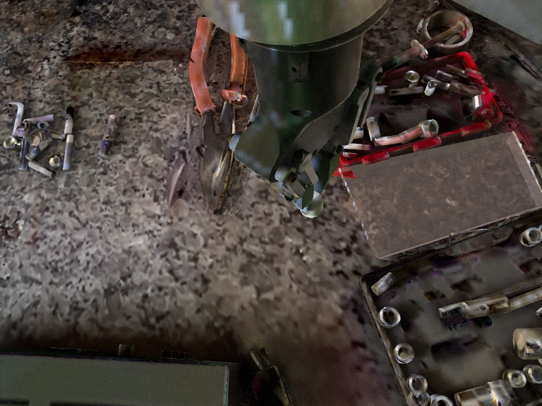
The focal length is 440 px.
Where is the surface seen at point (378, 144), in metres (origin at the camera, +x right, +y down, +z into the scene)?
(0.097, -0.052, 0.392)

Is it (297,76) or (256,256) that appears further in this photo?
(256,256)

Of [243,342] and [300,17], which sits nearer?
[300,17]

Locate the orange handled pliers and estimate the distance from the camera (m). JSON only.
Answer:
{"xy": [217, 146], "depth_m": 0.416}

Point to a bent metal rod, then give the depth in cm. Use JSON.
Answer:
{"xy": [17, 122], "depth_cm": 45.7}

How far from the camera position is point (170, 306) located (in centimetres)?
38.3

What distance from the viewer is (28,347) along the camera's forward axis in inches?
14.97

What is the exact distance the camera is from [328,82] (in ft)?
0.59

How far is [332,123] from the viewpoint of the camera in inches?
9.42

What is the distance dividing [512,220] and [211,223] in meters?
0.26

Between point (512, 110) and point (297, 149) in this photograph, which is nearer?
point (297, 149)

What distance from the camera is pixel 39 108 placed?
1.535 feet

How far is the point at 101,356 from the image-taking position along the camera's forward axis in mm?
309

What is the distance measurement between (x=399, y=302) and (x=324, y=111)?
21.6 cm

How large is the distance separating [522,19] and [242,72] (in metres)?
0.36

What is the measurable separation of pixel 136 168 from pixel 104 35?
17.7 cm

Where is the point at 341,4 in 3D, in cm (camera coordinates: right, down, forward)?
(2.1, -6.0, 13.1)

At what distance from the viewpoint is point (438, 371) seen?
1.097 ft

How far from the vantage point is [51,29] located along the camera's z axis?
0.51 m
